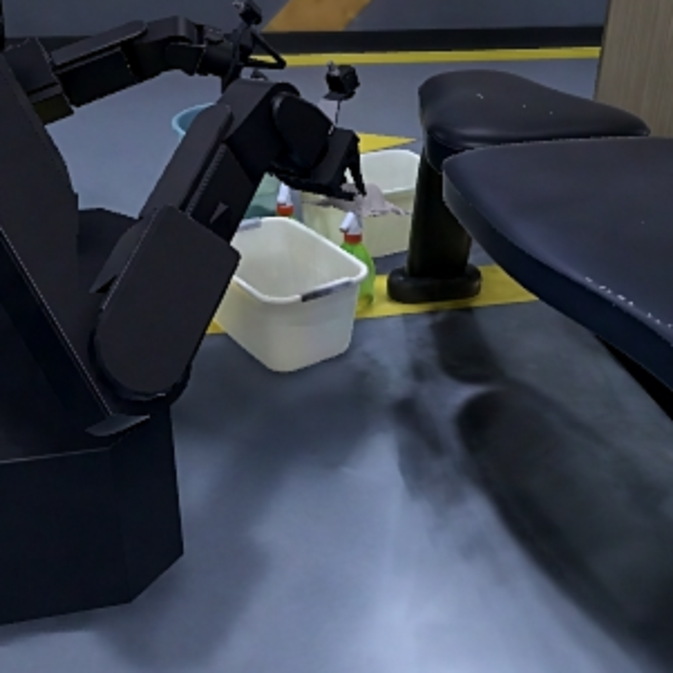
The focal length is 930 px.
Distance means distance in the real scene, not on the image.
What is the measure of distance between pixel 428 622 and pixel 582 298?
0.446 meters

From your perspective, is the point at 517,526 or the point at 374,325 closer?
the point at 517,526

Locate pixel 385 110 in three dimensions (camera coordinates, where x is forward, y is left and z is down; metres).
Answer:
(2.677, -0.143, -0.652)

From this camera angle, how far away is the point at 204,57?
1437 millimetres

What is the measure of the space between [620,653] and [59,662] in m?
0.597

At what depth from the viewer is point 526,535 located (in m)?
1.162

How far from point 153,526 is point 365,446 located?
383mm

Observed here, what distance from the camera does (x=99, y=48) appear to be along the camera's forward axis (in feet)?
4.599

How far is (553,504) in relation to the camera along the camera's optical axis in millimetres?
1213

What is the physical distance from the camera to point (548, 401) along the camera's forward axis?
4.647 feet

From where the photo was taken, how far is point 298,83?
289.5cm

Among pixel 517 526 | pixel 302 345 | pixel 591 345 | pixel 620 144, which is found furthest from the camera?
pixel 591 345

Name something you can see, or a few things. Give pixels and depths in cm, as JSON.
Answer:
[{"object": "pale grey frayed cloth", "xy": [372, 197], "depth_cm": 108.3}]

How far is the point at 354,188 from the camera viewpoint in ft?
3.486

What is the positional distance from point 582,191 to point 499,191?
0.289 ft

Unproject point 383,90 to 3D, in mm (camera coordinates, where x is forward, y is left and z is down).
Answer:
(2854, -146, -757)

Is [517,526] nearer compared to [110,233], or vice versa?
[517,526]

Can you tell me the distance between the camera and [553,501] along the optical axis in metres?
1.217
